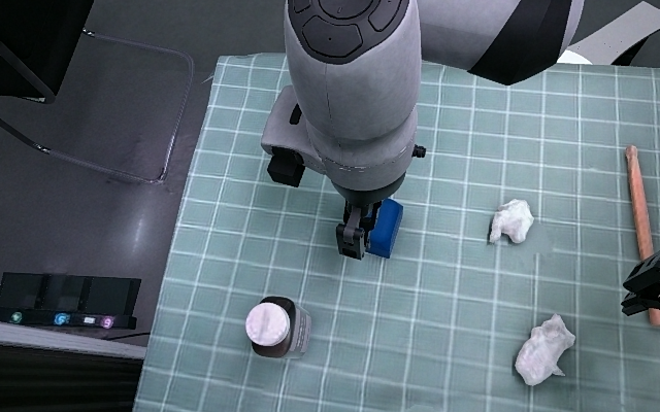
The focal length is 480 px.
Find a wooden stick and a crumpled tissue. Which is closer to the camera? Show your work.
Wooden stick: at (633, 170), depth ≈ 62.0 cm
Crumpled tissue: at (556, 335), depth ≈ 54.5 cm
Comparison: 54.5 < 62.0
Answer: crumpled tissue
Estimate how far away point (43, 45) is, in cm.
115.1
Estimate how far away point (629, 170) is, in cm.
62.5
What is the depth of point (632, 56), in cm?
142.8
